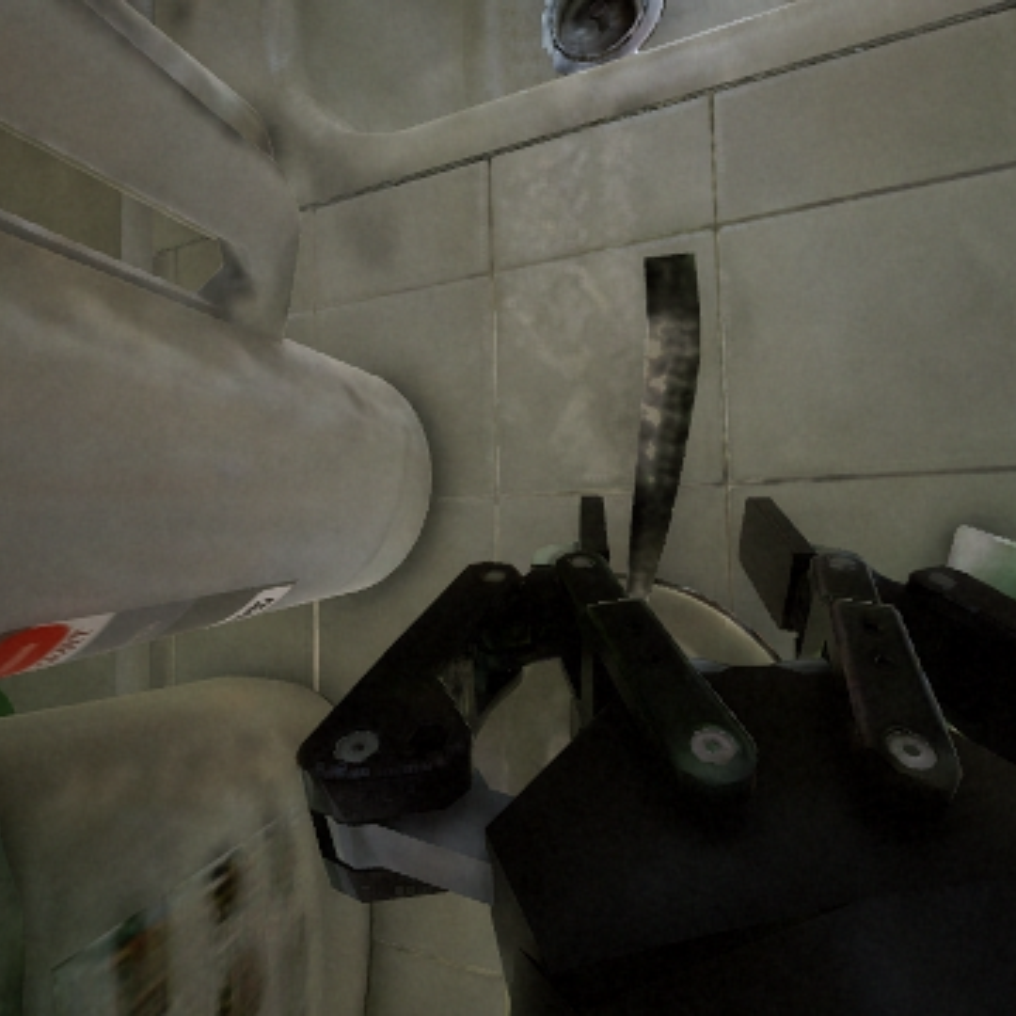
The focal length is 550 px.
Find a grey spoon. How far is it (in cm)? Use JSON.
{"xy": [661, 481], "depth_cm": 16.6}
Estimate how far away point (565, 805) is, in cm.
7.3
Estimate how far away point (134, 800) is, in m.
0.182
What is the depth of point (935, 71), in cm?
21.2
